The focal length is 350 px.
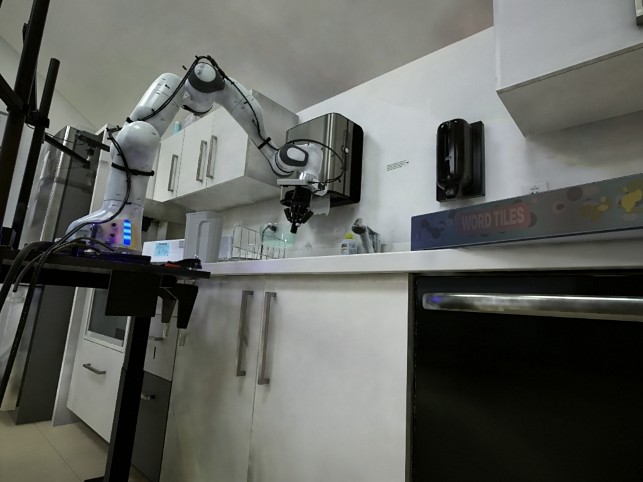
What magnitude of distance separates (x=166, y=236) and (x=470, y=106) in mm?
1766

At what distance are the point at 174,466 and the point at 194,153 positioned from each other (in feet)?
5.156

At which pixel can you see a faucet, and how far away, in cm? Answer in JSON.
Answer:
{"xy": [364, 236], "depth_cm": 125.4}

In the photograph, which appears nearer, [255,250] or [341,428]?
[341,428]

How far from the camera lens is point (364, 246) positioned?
129.7cm

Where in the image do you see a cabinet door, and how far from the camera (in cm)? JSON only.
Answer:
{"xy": [334, 342], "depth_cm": 80.7}

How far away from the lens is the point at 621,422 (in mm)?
465

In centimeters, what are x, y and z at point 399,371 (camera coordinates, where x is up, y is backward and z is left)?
(-25.4, -68.9, -15.2)

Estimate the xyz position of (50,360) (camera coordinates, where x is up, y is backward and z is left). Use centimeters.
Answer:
(-67.0, -198.6, 151.8)

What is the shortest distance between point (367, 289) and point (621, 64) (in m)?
0.791

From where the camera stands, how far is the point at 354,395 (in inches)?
29.43

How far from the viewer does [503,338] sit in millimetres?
575

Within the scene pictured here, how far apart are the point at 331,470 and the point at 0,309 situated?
719 millimetres

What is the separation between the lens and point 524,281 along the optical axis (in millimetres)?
569

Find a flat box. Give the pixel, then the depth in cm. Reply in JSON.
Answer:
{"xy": [562, 203], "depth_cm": 50.1}

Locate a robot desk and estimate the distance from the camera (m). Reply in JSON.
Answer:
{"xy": [139, 294], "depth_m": 0.863}

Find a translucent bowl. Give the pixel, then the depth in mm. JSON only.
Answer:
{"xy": [286, 240], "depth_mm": 1326}

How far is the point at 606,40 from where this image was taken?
2.621 ft

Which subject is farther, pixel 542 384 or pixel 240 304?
pixel 240 304

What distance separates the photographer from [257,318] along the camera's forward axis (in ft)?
3.293

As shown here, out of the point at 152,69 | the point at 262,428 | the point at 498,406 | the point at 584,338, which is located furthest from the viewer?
the point at 152,69

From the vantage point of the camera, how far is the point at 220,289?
1153mm
